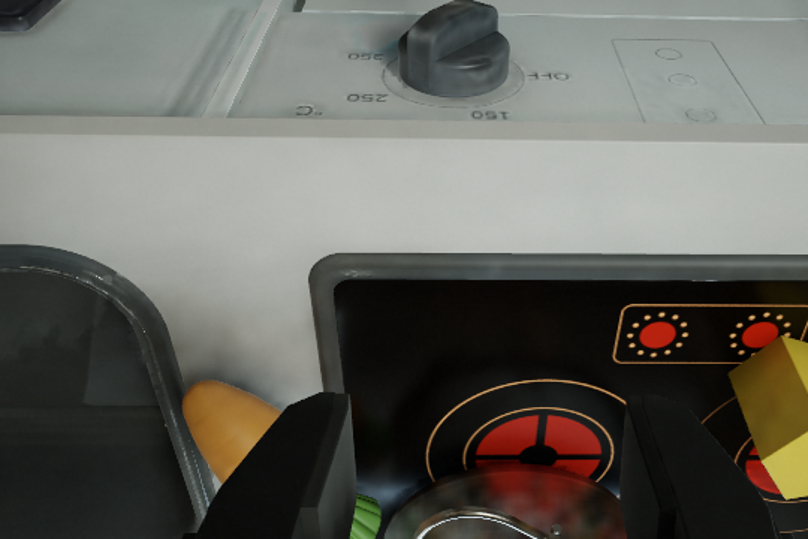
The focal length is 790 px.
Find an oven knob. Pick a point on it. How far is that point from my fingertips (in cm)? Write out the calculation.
Where the fingertips would meet: at (487, 441), depth ~ 15.6 cm
Oven knob: at (472, 59), depth ~ 27.0 cm
Forward = object depth - fingertip depth = 27.0 - 15.6 = 11.4 cm
Right of the fingertips ~ -0.4 cm
Down from the fingertips ~ -10.6 cm
Distance = sqrt(forward**2 + right**2 + down**2) = sqrt(11.4**2 + (-0.4)**2 + (-10.6)**2) = 15.6 cm
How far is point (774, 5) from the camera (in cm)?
35.9
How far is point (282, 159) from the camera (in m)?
0.235
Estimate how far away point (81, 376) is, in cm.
37.4
